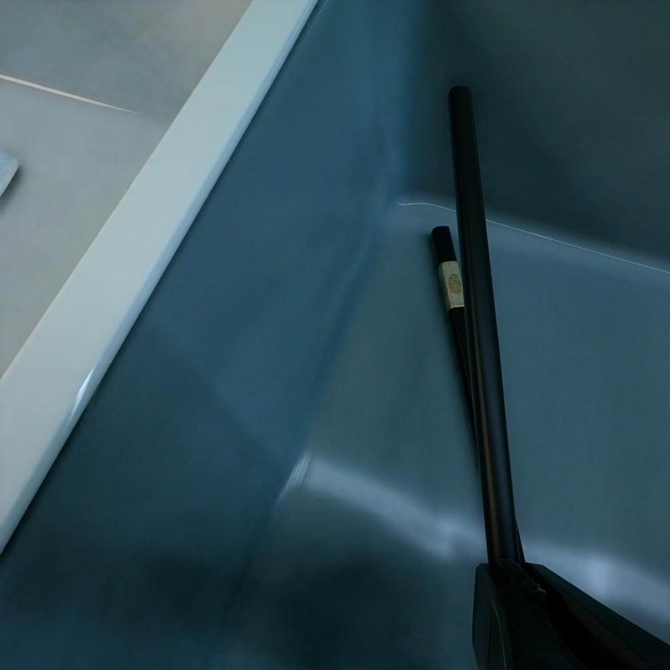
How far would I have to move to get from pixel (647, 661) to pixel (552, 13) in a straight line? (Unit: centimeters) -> The distance is about 16.3 centimeters.
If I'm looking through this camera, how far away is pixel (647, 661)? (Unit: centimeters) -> Roughly 7.1 centimeters.
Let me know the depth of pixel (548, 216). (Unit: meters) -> Pixel (548, 216) sits about 0.190 meters away.
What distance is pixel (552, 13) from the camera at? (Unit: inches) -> Somewhere near 5.6 inches.
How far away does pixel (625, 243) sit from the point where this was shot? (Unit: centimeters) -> Its depth is about 18.7 centimeters.
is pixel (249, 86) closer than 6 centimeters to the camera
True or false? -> false
